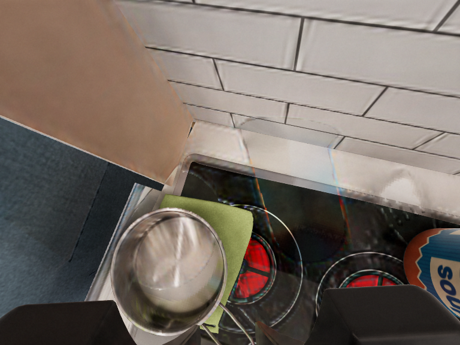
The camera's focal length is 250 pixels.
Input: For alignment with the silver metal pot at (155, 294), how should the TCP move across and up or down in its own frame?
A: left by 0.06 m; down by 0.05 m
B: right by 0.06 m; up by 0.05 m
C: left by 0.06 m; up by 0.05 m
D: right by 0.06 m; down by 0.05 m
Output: A
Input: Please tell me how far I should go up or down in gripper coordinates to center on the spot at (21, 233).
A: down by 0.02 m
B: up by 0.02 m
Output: A
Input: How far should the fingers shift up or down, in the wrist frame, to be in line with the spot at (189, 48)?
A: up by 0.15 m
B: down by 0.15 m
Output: A
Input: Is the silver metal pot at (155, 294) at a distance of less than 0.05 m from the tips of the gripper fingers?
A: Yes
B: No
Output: B
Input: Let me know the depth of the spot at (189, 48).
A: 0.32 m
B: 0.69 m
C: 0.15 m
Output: C
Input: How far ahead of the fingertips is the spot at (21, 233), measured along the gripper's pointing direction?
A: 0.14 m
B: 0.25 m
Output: A
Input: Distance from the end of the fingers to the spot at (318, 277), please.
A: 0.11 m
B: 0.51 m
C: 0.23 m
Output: A
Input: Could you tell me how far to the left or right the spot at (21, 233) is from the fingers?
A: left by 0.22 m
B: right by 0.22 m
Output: A
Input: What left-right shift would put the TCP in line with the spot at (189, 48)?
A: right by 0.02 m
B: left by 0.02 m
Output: B
